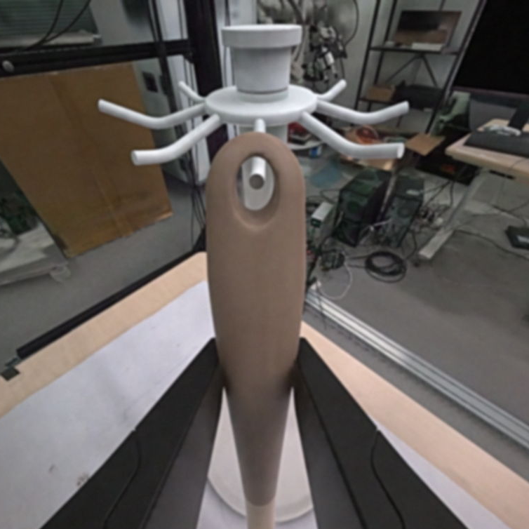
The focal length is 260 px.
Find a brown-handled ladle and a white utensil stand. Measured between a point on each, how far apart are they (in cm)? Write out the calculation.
Brown-handled ladle: at (246, 256), depth ≈ 5.3 cm
White utensil stand: at (266, 50), depth ≈ 7.5 cm
Offset across the image ≈ 6.2 cm
Depth offset = 7.5 − 5.3 = 2.2 cm
Distance = √(offset across the image² + depth offset²) = √(6.2² + 2.2²) = 6.6 cm
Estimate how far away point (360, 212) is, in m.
1.45
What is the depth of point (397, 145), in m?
0.07
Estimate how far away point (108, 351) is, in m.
0.47
